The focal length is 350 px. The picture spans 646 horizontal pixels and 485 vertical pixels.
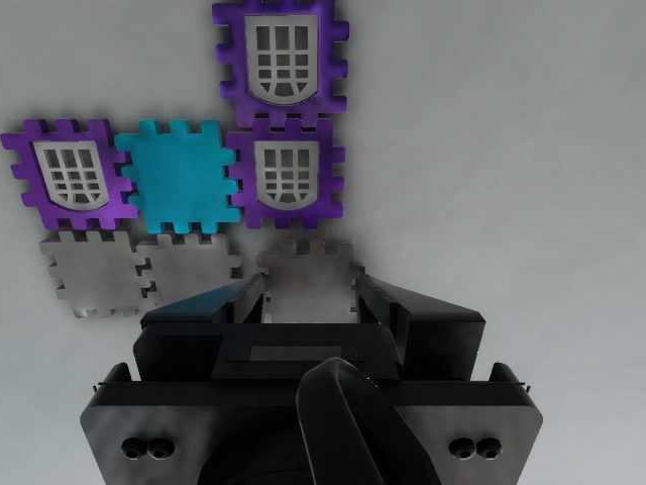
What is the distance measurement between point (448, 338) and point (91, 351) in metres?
0.208

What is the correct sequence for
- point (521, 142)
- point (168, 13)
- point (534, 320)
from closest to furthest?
point (168, 13)
point (521, 142)
point (534, 320)

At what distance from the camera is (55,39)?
140 millimetres

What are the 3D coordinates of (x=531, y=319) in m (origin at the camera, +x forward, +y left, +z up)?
(0.210, -0.121, -0.045)

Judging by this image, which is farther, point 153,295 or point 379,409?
point 153,295

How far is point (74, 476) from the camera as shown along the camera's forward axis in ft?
0.836

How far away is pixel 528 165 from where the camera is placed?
0.171 meters

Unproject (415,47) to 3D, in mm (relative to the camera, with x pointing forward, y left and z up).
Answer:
(148, -38, 81)

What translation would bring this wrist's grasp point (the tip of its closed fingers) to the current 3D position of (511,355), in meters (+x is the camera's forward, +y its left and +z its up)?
(0.042, -0.122, -0.048)

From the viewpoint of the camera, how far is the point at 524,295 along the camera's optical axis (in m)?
0.203

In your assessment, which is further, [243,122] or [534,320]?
[534,320]

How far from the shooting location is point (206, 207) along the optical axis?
167 millimetres

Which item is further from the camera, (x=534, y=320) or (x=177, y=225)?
(x=534, y=320)

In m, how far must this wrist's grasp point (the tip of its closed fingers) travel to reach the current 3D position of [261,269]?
0.029

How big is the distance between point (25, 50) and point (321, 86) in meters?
0.124

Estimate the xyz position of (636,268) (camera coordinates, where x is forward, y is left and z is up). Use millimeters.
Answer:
(198, -169, -14)

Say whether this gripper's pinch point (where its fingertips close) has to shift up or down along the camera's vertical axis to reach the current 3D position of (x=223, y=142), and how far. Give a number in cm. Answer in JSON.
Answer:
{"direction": "up", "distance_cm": 6.6}

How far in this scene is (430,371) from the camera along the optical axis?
0.108 metres

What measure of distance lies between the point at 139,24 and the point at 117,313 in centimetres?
14.7

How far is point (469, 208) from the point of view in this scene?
7.06 inches

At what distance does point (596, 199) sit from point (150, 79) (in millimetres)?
217

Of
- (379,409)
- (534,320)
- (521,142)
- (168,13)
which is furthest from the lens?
(534,320)

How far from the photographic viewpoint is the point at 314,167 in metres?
0.163

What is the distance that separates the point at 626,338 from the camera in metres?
0.219

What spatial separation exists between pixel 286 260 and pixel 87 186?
0.100 metres

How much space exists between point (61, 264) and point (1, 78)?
0.286 ft

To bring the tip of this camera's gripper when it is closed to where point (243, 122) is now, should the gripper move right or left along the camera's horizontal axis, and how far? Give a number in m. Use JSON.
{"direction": "left", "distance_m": 0.028}
